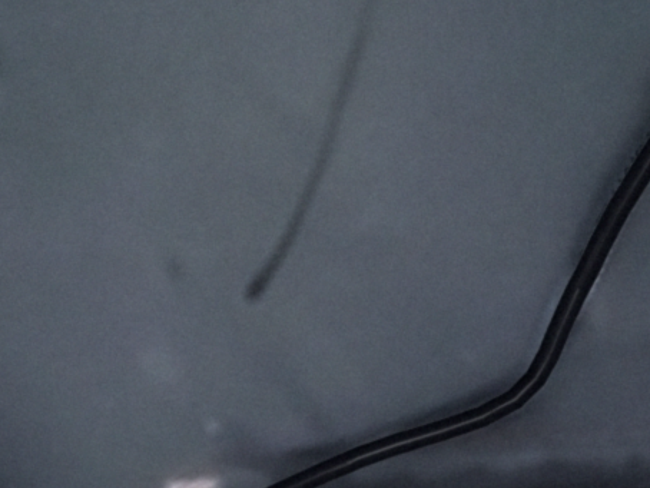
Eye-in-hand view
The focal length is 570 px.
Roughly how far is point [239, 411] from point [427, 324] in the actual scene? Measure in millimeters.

Approximately 50 millimeters.

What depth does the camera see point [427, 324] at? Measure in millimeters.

133 millimeters or so.

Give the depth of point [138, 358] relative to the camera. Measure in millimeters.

Looks like 136 millimeters.

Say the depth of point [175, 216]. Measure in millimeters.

About 134 millimeters.

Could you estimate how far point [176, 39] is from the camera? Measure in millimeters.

132 millimeters from the camera.

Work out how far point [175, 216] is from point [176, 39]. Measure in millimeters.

Close to 39 millimeters.

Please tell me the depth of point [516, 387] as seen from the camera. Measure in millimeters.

Looks like 129 millimeters.

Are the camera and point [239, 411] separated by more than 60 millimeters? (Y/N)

Y.

